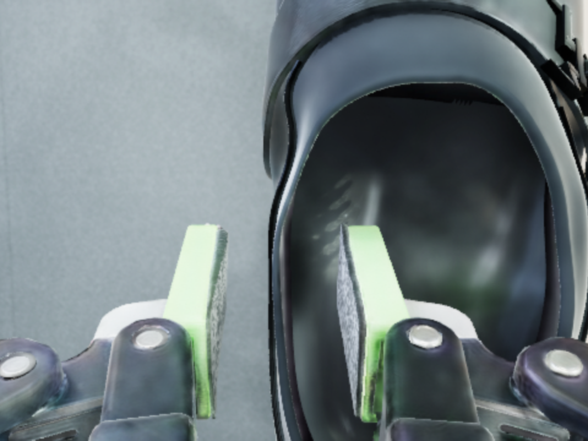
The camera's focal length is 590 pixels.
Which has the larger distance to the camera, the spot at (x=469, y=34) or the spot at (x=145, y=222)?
The spot at (x=145, y=222)
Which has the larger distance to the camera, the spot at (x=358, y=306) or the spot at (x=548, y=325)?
The spot at (x=548, y=325)
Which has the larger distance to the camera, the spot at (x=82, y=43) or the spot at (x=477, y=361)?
The spot at (x=82, y=43)
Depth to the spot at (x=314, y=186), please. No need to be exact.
Roughly 16 centimetres
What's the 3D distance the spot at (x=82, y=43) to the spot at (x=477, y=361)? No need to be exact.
Roughly 18 centimetres
